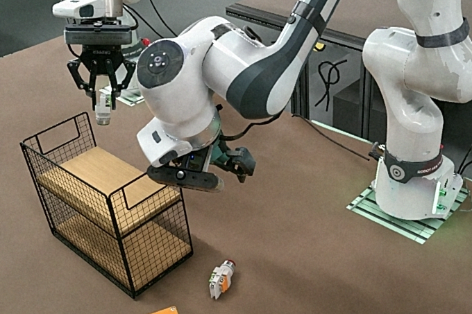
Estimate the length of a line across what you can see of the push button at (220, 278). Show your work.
Real size ≈ 4.3 cm
Opposite edges: (211, 275), (231, 282)
Size in pixels = √((231 − 211)² + (282 − 275)²) = 21 px
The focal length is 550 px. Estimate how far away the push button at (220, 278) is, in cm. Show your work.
Depth = focal length × real size / size in pixels = 550 × 4.3 / 21 = 112.6 cm
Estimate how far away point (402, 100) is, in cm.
108.9
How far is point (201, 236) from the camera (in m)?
1.215
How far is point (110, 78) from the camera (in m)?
1.099
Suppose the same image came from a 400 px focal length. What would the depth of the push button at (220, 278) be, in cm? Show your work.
Depth = focal length × real size / size in pixels = 400 × 4.3 / 21 = 81.9 cm
